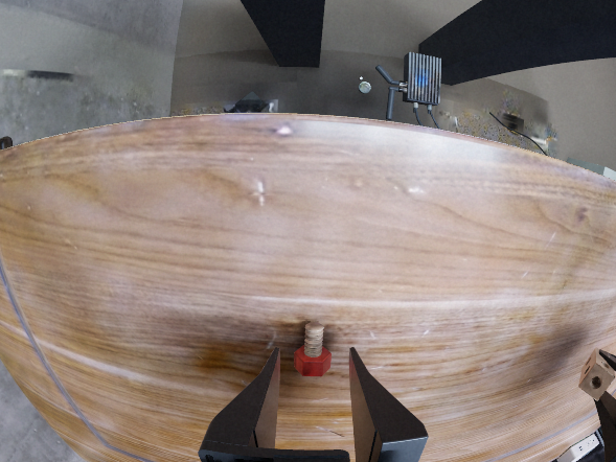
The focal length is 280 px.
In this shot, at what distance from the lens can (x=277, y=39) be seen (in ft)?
1.87

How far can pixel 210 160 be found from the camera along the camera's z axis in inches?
5.65

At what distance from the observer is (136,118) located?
72.4 centimetres

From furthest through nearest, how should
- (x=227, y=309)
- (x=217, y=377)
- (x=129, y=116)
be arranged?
1. (x=129, y=116)
2. (x=217, y=377)
3. (x=227, y=309)

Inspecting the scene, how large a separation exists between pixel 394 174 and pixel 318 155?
0.04 m

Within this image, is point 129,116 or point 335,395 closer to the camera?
point 335,395

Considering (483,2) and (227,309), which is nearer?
(227,309)

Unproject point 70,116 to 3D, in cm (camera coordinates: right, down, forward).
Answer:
(-54.7, -26.6, 44.8)

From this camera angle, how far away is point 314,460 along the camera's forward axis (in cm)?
8.1

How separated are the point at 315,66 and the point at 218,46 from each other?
37.1 centimetres

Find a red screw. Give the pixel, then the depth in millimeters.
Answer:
(312, 350), 169 millimeters

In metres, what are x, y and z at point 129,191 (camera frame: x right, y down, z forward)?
(-0.111, -0.025, 0.150)

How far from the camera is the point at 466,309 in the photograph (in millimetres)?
175

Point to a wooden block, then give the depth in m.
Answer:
(589, 380), 0.140 m

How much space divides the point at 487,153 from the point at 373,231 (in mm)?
84

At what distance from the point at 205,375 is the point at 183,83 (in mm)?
1037

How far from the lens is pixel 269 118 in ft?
0.45

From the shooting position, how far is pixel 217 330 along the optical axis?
18.4cm

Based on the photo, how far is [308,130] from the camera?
0.451 feet
